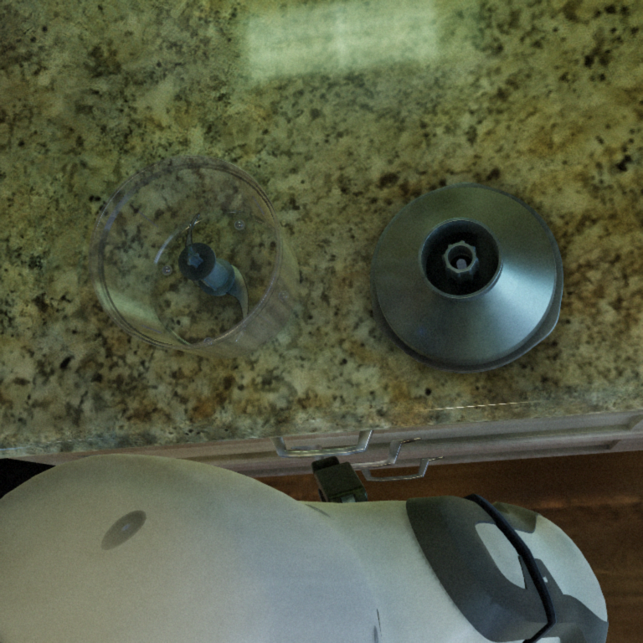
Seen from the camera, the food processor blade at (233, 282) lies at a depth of 79.1cm.
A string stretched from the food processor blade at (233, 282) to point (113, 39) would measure 24.5cm.
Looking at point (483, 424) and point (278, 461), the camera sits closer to point (483, 424).
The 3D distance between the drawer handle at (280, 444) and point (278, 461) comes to 40.6cm.
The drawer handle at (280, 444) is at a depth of 89.2cm.
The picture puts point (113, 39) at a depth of 87.7cm.
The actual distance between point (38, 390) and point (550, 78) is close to 46.2cm.
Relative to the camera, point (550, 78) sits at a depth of 80.0cm.
